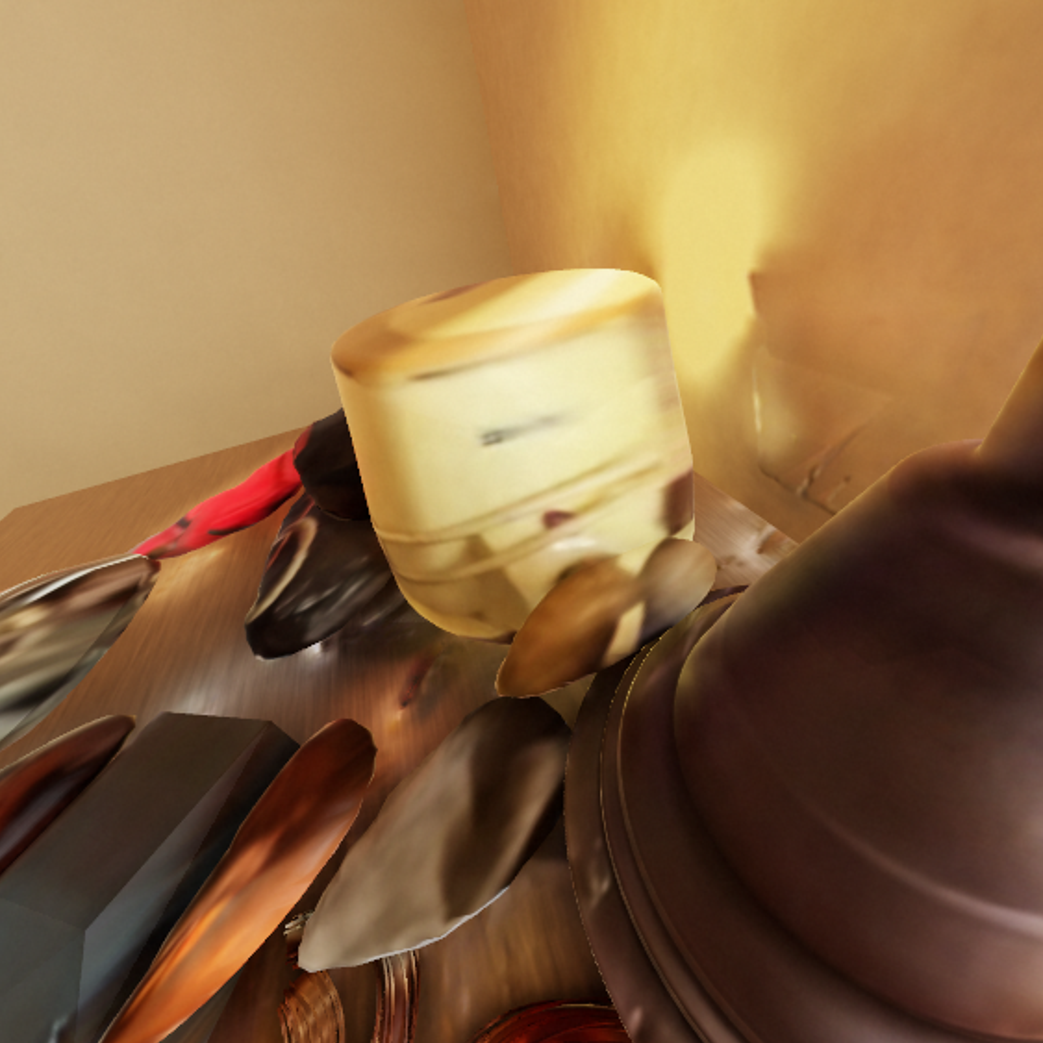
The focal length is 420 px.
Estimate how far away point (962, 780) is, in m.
0.071
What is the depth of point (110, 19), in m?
0.694
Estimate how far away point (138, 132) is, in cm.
76.6
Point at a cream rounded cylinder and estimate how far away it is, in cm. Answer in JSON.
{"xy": [549, 540], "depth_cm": 19.8}
